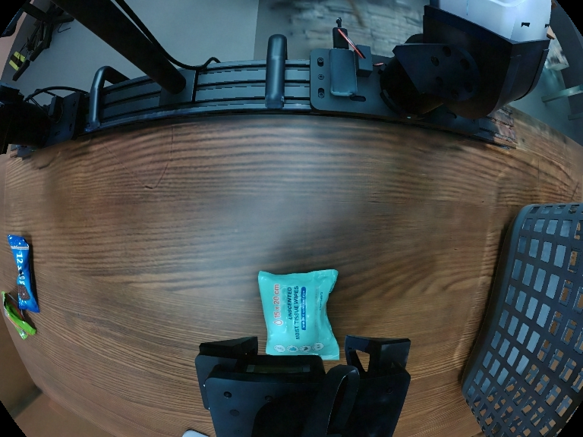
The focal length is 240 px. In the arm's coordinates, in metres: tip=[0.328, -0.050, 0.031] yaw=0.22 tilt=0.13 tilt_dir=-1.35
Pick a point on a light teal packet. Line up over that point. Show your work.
Light teal packet: pixel (289, 325)
Where the gripper would land: (299, 317)
Offset right in the image ≈ -0.011 m
Offset up in the image ≈ -0.012 m
Image right, in the arm's axes = (cos(yaw), sin(yaw)) = (cos(0.22), sin(0.22)) = (0.976, 0.218)
Image up, in the arm's axes = (-sin(yaw), cos(yaw)) = (-0.218, 0.976)
Move = offset right × image right + offset up × image up = -0.011 × (0.976, 0.218) + (-0.012) × (-0.218, 0.976) = (-0.008, -0.014) m
Target = tip + move = (0.328, -0.050) + (-0.008, -0.014) = (0.320, -0.064) m
Distance to move = √((-0.008)² + (-0.014)²) = 0.016 m
Already lined up (within 0.02 m)? 0.016 < 0.02, so yes
